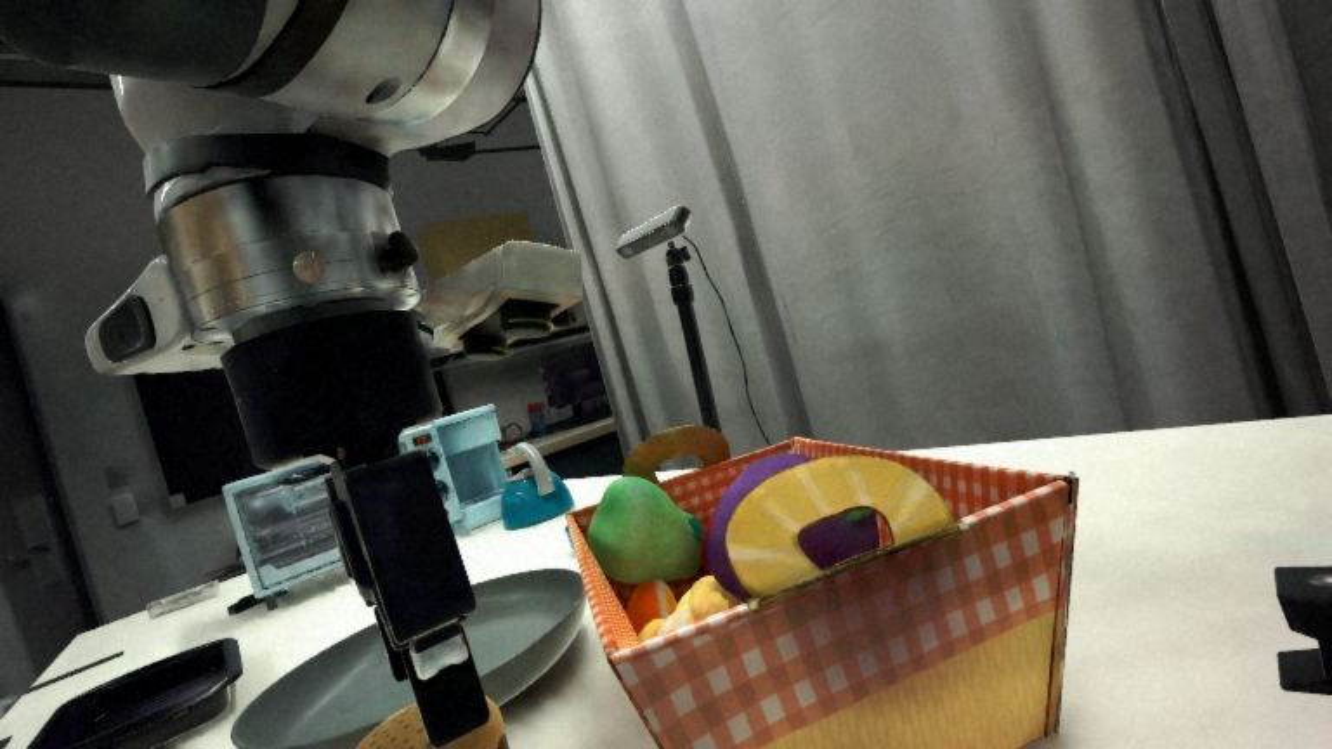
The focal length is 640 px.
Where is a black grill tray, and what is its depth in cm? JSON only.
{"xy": [151, 690], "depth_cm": 68.6}
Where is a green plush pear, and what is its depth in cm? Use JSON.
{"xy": [656, 538], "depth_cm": 38.4}
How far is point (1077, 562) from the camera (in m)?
0.38
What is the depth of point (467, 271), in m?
0.27
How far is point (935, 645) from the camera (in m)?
0.23
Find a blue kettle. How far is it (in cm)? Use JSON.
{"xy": [540, 496], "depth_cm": 102.0}
